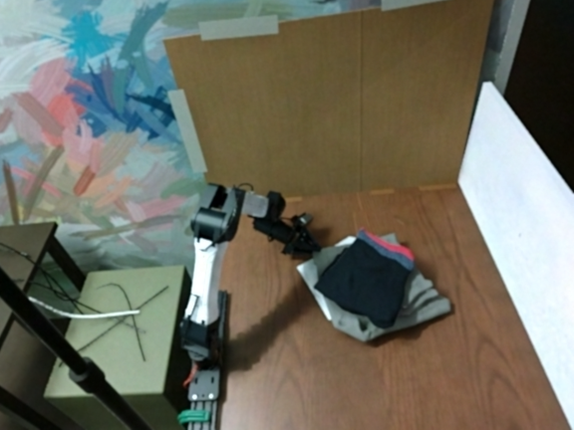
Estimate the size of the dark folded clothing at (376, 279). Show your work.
True size ≈ 20.1 cm
Edge pixels: (334, 258), (404, 294)
Size in pixels = sqrt((404 - 334)^2 + (294 - 258)^2) = 79 px
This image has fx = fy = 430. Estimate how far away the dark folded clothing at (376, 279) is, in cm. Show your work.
Depth = focal length * true size / size in pixels = 430 * 20.1 / 79 = 109.4 cm
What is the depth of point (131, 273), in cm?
164.7
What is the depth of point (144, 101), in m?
1.253
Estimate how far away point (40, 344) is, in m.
2.061
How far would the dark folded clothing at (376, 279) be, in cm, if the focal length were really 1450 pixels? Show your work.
Depth = focal length * true size / size in pixels = 1450 * 20.1 / 79 = 368.9 cm
